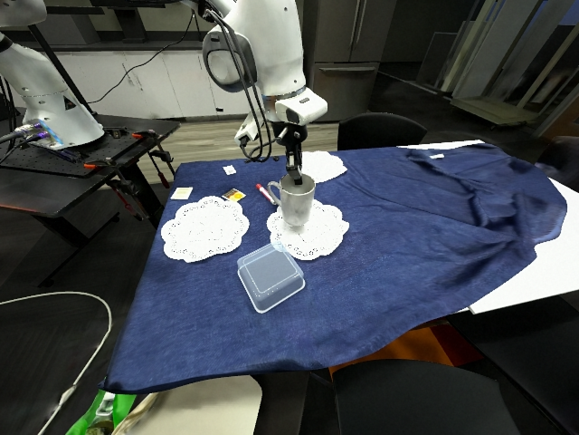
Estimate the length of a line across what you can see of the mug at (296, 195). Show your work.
Physical span ≈ 13.6 cm
Edges: (284, 175), (309, 218)
Span in the image = sqrt((309 - 284)^2 + (218 - 175)^2) = 50 px
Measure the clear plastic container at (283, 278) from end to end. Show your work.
Physical span ≈ 13.9 cm
Edges: (245, 288), (296, 263)
Span in the image = sqrt((296 - 245)^2 + (288 - 263)^2) = 57 px
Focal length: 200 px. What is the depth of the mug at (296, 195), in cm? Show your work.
Depth = focal length * physical span / span in the image = 200 * 13.6 / 50 = 54.4 cm
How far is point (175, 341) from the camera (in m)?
0.402
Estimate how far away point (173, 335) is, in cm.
40.8
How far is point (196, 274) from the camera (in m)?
0.502
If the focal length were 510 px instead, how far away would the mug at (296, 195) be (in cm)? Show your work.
Depth = focal length * physical span / span in the image = 510 * 13.6 / 50 = 138.7 cm
